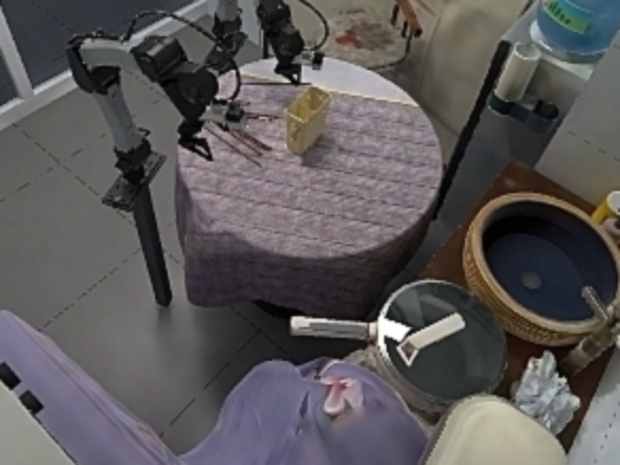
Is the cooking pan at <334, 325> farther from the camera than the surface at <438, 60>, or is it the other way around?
the surface at <438, 60>
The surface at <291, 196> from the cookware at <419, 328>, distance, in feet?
1.8 feet
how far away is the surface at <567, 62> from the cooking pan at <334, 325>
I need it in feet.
3.6 feet
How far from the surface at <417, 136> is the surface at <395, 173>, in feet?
0.6 feet
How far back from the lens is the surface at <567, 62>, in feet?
5.5 feet
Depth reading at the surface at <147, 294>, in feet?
7.5 feet
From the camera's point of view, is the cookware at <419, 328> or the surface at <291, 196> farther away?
the surface at <291, 196>
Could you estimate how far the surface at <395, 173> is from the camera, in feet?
5.6 feet
